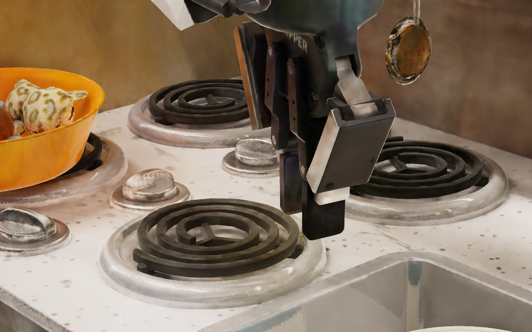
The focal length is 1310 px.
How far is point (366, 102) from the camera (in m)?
0.63
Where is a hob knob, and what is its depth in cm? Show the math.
Location: (158, 183)
Opposite edges: (122, 189), (173, 181)
Apparent size = √((173 - 122)² + (189 - 181)²) = 52 px
Actual size ≈ 3.5 cm
Distance = focal length × actual size / apparent size = 1310 × 3.5 / 52 = 88.2 cm
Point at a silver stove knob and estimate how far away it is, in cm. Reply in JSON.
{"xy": [18, 222], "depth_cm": 80.9}
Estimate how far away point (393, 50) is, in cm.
93.1
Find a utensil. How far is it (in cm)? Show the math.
Location: (402, 57)
Opposite edges: (408, 16), (408, 83)
Apparent size = 83 - 16 = 67 px
Actual size ≈ 4.7 cm
Distance = focal length × actual size / apparent size = 1310 × 4.7 / 67 = 91.9 cm
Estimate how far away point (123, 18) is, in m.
1.04
